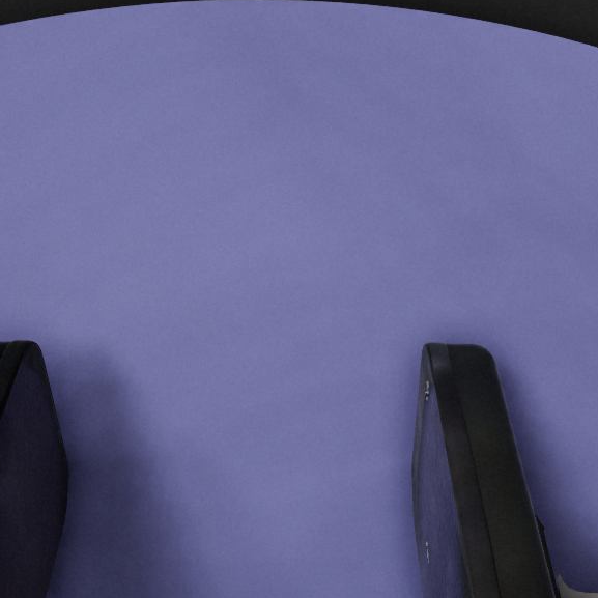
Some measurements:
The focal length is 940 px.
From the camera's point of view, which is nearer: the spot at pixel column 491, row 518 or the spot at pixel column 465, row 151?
The spot at pixel column 491, row 518
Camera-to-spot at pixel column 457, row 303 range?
Roughly 0.104m
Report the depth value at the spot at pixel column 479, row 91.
Roughly 0.110m
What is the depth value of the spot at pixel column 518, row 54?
Roughly 0.111m
